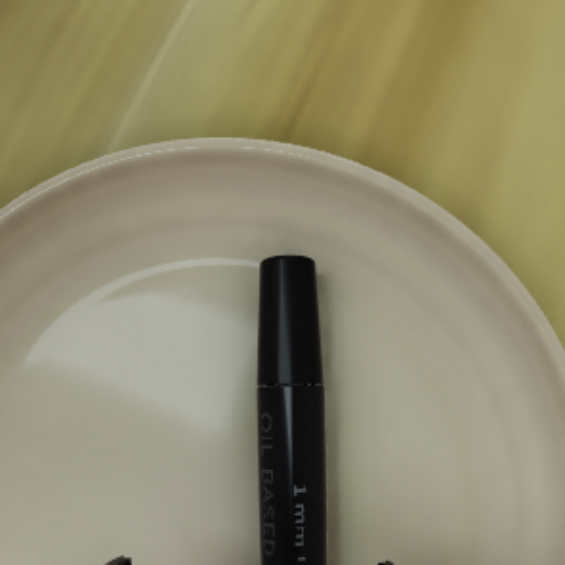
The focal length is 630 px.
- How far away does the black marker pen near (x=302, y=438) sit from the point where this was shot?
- approx. 13.8 cm
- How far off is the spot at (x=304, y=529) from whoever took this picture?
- approx. 13.4 cm
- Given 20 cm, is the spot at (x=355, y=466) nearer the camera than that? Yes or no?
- yes
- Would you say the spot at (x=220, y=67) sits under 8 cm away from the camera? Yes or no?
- no
